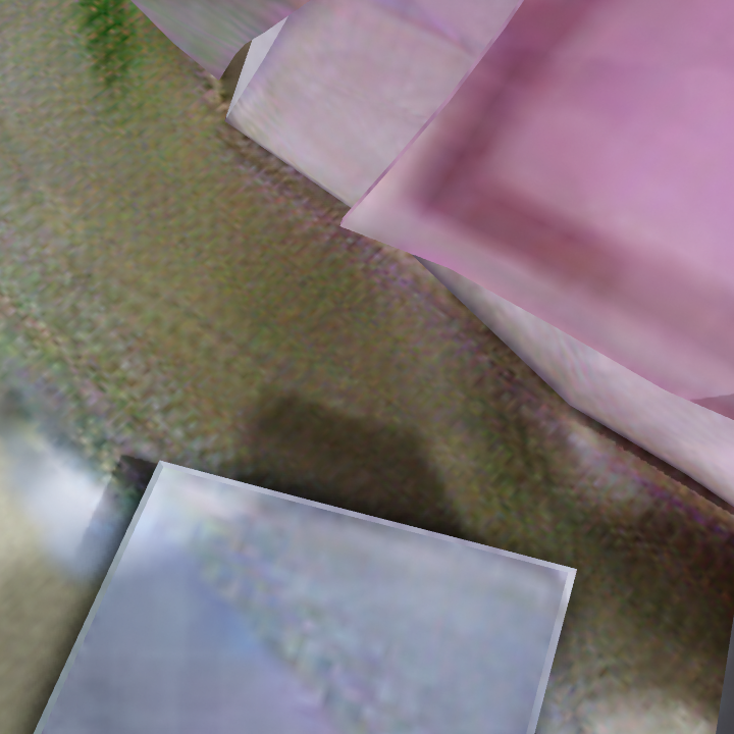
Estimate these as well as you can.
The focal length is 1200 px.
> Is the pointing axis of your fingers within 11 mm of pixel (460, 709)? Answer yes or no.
no
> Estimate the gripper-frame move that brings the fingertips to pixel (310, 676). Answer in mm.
right: 3 mm; down: 13 mm; forward: 9 mm
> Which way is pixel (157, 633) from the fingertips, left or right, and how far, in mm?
left: 13 mm
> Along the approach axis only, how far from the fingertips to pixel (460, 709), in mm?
~7 mm
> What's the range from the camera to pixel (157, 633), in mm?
~128 mm
